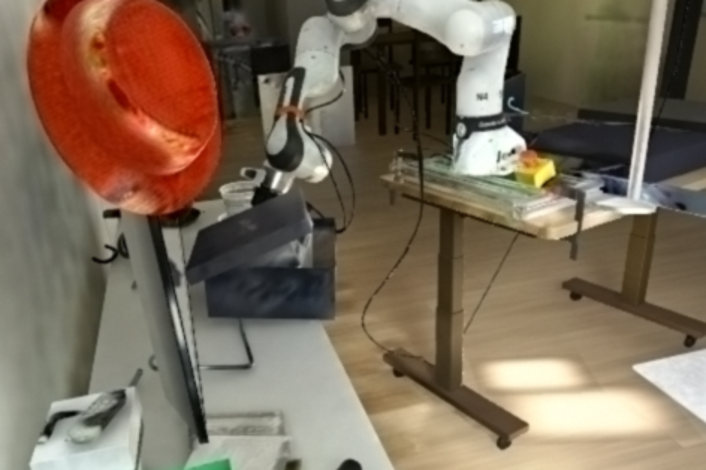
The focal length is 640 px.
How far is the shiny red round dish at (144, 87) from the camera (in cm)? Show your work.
Physical size ≈ 18.9 cm
Edges: (46, 132), (204, 53)
Size in pixels = √((204 − 46)² + (132 − 53)²) = 177 px
Distance from the camera = focal length × physical size / size in pixels = 640 × 18.9 / 177 = 68.3 cm
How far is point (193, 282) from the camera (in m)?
1.300
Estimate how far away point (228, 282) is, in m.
1.310
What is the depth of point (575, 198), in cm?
141.2
